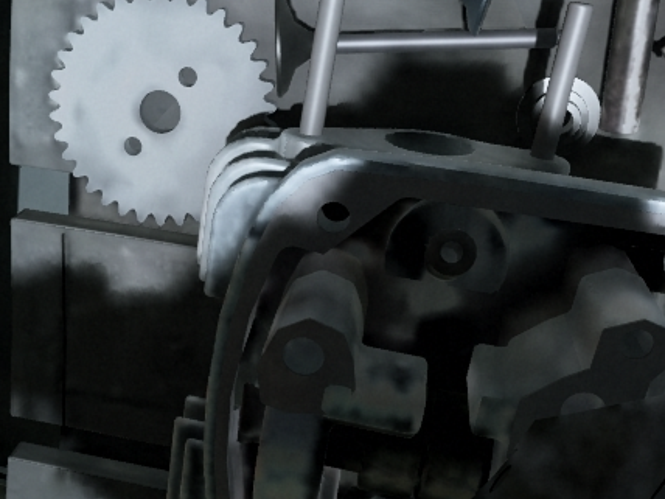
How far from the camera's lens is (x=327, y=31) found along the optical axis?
0.695 feet

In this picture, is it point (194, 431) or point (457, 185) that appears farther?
point (194, 431)

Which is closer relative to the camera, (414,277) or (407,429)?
(407,429)

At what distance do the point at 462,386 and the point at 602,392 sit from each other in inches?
2.19

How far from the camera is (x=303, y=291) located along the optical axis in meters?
0.195

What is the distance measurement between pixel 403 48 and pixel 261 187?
63 millimetres

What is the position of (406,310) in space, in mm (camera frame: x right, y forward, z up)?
(17, 224, -15)

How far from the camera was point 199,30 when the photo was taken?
0.255 meters

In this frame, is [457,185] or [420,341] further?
[420,341]

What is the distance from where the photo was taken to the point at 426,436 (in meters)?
0.204

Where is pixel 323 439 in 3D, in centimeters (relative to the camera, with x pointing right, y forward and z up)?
(-0.2, 19.1, -3.9)

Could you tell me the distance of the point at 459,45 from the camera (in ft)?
0.810

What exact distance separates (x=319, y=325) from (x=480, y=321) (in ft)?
0.193

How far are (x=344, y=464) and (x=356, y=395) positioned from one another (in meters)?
0.030

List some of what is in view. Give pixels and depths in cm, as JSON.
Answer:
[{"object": "engine valve", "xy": [549, 36], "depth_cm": 24.7}, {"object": "metal pin", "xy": [626, 38], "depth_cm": 24.2}, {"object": "silver sprocket", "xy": [219, 108], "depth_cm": 26.1}]

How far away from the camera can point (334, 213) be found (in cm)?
20.7

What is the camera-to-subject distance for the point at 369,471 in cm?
20.2

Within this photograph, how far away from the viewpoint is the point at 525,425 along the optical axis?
0.181 metres
